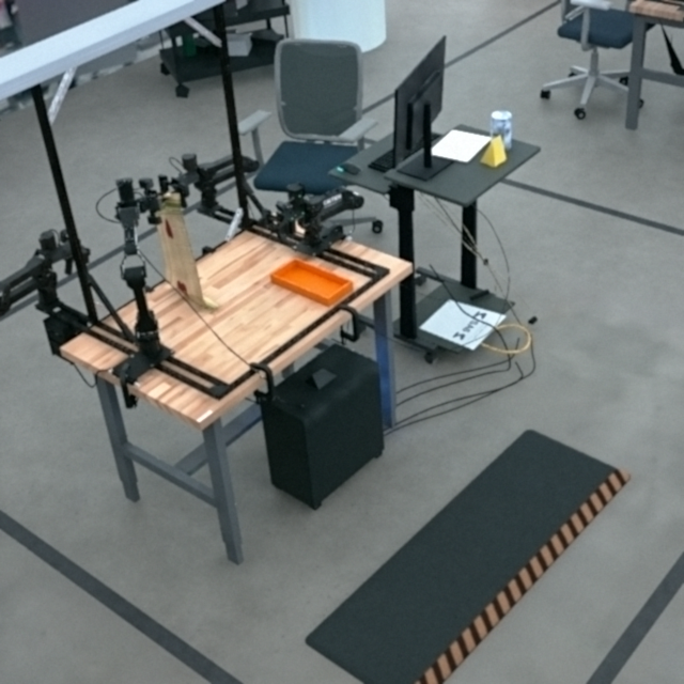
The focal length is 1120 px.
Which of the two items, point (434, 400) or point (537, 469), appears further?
point (434, 400)

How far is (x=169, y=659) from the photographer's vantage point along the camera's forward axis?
4.080 metres

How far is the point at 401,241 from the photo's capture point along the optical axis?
5.126 meters

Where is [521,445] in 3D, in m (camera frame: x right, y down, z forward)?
(0.781, 0.450, 4.870)

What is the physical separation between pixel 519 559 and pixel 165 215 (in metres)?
1.915

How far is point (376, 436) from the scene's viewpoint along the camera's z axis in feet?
15.754

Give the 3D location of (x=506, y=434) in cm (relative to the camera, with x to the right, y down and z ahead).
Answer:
(72.8, 41.0, 495.3)

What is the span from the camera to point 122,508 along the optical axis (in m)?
4.741

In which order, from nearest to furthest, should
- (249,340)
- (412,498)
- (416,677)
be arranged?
(416,677)
(249,340)
(412,498)

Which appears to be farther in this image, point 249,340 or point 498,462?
point 498,462

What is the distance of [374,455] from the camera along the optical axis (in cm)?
484.5

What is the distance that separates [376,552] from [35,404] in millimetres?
1930

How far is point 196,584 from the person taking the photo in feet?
14.330

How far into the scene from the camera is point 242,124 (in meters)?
5.854

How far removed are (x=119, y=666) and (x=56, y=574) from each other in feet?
1.867

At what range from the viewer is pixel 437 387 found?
523.9cm

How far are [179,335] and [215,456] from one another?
51.5 cm
